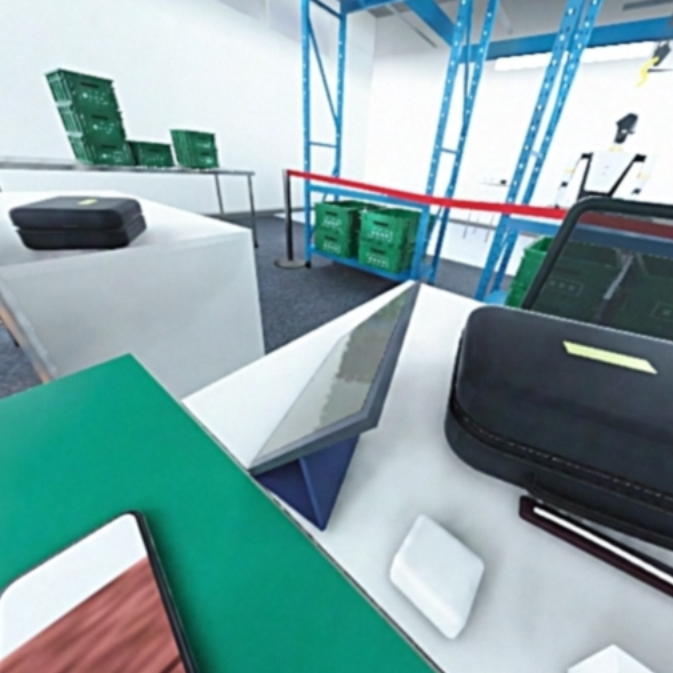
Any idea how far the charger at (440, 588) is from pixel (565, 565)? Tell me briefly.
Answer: Estimated: 0.11 meters.
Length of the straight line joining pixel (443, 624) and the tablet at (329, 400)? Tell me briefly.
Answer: That's roughly 0.14 meters.
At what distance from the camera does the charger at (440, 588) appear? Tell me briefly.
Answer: The camera is 0.16 meters from the charger at (440, 588).
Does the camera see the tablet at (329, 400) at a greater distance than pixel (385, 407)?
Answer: no
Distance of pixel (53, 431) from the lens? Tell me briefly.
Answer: Pixel (53, 431) sits about 0.28 meters away.
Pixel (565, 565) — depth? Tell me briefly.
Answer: Somewhere near 0.19 meters.
